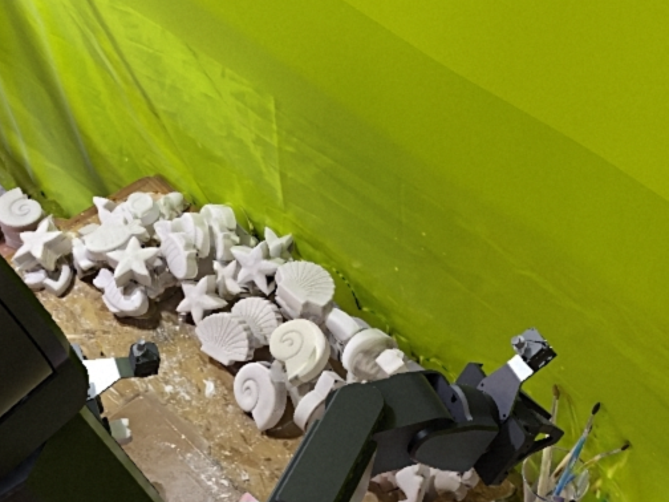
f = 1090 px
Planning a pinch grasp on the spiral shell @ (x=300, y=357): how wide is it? Around 0.2ft, I'd say.
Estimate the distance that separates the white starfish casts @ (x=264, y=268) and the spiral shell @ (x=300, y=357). Somewhere around 0.4ft.
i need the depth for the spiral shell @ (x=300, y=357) I'd say 4.1ft.
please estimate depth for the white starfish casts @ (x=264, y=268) It's roughly 4.3ft from the lens.
